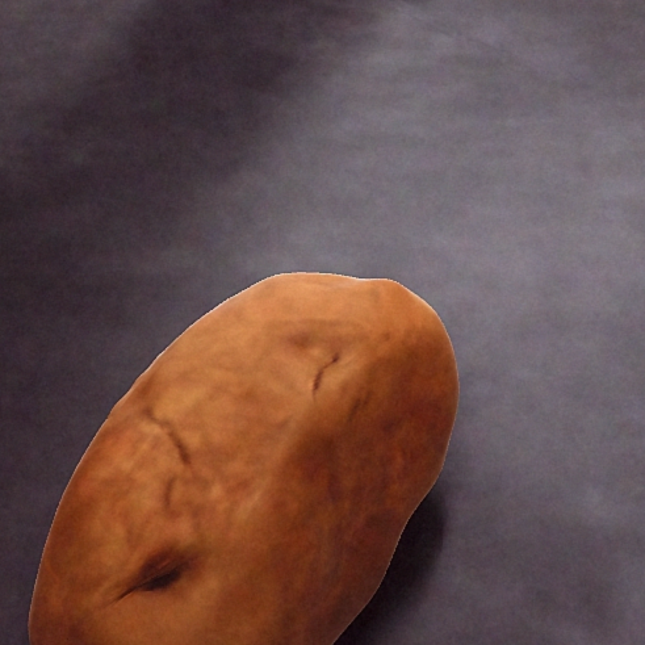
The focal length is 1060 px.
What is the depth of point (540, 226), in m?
0.30
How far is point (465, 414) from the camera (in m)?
0.24
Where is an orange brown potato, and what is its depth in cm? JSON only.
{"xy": [171, 582], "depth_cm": 16.4}
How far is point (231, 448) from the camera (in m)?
0.17
